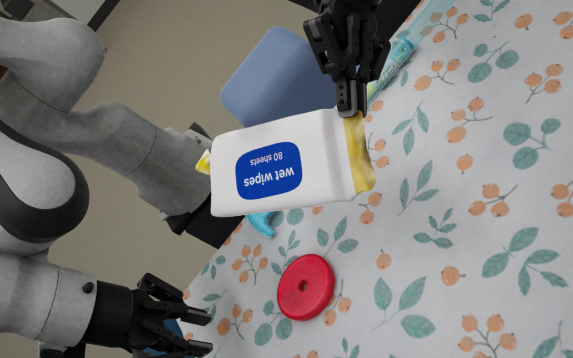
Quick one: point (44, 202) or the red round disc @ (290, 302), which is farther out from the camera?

the red round disc @ (290, 302)

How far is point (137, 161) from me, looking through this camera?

40.0 inches

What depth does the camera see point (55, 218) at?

24.0 inches

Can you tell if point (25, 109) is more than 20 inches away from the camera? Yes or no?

yes

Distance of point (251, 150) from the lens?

27.0 inches

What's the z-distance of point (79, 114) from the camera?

39.5 inches

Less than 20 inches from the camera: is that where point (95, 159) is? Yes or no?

no

